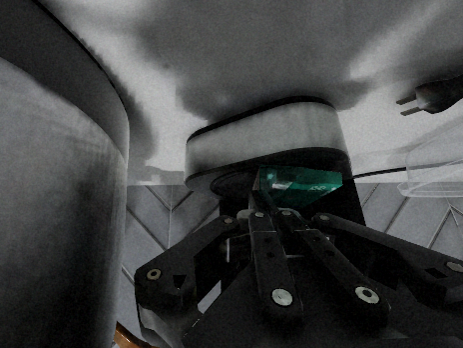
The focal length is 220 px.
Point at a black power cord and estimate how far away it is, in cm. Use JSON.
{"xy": [441, 90], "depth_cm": 14.1}
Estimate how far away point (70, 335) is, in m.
0.09
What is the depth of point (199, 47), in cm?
12.2
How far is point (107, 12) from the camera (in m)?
0.10
